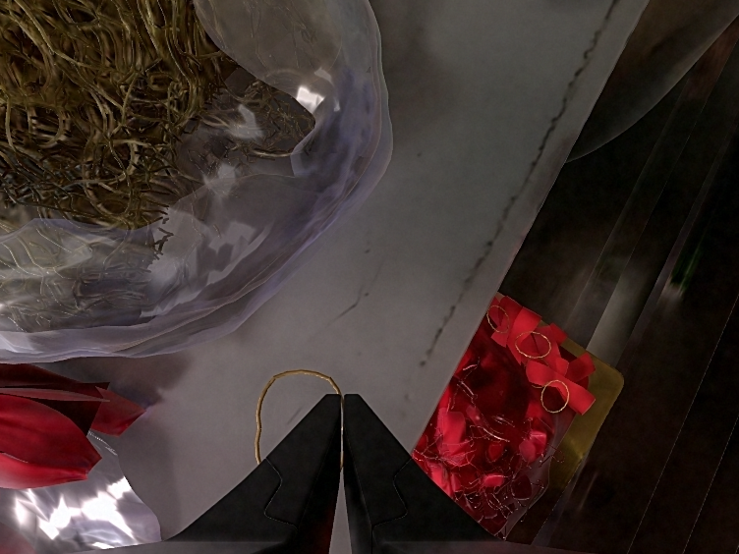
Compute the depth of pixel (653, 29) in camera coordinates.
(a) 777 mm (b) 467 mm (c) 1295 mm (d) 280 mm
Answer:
b
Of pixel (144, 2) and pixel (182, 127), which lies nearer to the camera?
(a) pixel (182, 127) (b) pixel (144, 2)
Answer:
b
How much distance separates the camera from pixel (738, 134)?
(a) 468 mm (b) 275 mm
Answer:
a
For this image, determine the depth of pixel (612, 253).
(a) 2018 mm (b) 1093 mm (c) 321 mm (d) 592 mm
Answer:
d
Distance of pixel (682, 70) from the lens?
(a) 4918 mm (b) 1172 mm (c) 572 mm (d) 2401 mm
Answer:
c
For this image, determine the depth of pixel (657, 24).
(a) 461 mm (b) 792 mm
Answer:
a
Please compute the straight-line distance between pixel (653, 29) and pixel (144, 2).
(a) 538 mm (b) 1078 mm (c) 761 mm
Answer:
a
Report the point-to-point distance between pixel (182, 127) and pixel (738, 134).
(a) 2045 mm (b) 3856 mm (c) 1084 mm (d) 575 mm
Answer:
d
